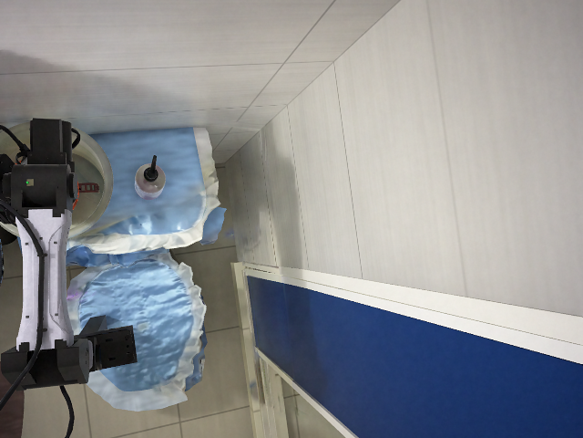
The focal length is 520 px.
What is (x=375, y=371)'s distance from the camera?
0.920 meters

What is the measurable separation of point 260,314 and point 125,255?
2.228ft

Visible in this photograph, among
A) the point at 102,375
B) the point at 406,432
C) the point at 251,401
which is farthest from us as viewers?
the point at 251,401

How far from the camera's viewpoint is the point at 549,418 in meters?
0.521

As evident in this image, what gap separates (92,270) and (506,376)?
4.074 ft

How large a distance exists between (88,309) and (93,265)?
0.968 ft

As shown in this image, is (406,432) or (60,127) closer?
(60,127)

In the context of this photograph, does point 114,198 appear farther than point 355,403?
Yes

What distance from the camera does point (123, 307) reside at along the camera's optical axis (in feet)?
5.001

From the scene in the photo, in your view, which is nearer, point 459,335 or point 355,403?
point 459,335

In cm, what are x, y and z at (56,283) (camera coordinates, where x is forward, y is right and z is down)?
(66.5, -30.4, 8.3)

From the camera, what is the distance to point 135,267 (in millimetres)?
1538

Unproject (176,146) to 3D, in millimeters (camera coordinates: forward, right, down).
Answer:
(1272, -284, -179)

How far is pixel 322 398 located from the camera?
123.8cm

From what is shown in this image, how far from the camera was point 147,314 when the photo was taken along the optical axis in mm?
1543

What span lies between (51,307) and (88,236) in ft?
1.911

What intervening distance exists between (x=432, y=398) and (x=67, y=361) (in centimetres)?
50.0

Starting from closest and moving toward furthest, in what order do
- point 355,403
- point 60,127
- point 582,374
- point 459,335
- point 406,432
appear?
point 582,374, point 459,335, point 60,127, point 406,432, point 355,403

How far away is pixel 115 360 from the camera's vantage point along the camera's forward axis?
3.594ft

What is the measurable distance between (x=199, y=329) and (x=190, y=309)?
0.220ft

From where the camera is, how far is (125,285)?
152.8 cm

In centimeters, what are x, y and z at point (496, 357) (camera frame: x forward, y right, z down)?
(59.0, 23.5, 15.8)

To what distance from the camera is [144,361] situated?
1535 mm
